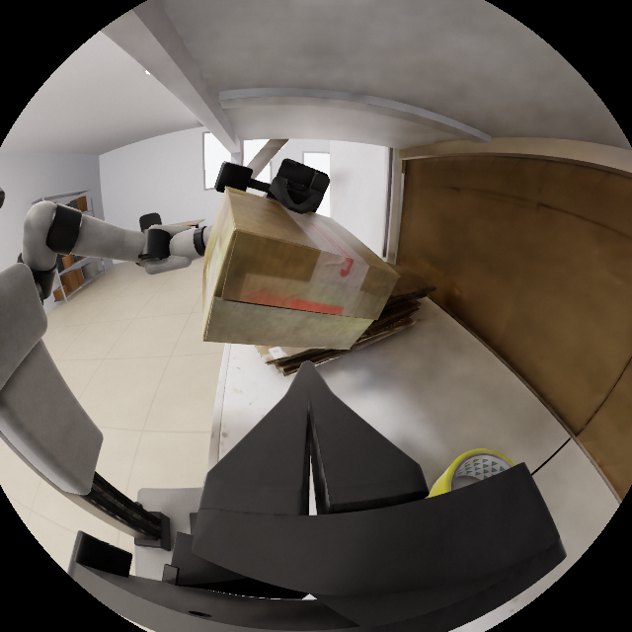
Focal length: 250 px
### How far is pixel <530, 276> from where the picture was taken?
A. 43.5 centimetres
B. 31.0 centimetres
B

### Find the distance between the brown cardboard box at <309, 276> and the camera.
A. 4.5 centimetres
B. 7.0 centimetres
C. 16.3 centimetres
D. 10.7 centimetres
C

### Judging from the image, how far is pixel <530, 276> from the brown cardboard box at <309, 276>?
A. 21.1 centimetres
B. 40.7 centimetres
B

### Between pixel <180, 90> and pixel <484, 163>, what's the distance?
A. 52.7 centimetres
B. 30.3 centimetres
A

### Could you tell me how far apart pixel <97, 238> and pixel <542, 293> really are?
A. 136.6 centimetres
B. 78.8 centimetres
B

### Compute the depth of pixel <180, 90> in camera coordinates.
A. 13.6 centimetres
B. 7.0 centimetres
A

